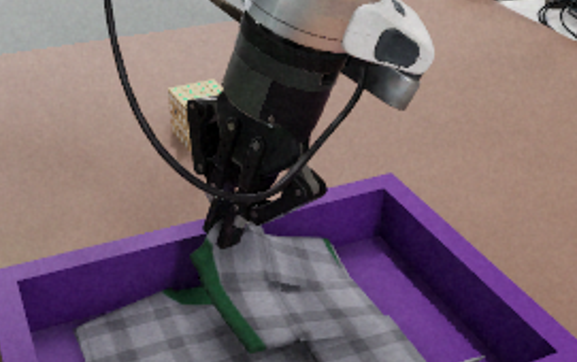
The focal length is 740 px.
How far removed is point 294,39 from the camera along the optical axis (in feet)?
1.52

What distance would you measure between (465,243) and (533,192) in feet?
0.73

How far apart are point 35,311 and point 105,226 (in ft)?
0.53

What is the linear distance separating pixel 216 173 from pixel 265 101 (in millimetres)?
95

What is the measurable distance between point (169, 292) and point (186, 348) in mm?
73

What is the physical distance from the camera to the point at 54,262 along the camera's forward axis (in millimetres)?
606

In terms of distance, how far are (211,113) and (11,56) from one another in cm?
68.1

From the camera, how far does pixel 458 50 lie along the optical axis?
117.1cm

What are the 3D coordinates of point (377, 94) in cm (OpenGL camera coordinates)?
(6.6, 6.4, -55.3)

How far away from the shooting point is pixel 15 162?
0.86m

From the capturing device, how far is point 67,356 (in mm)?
592

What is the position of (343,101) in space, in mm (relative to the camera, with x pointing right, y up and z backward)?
(75, 108, -1010)

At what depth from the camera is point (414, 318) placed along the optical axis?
63.6 cm

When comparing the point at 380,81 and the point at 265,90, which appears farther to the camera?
the point at 380,81

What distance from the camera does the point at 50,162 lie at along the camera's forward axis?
861 mm

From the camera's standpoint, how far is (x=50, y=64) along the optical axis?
1.10m

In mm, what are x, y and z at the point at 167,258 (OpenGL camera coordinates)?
(-105, -67, -639)

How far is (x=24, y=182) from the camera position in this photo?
2.707 feet

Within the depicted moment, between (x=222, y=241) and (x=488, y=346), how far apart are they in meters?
0.23

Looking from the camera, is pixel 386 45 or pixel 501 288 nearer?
pixel 386 45
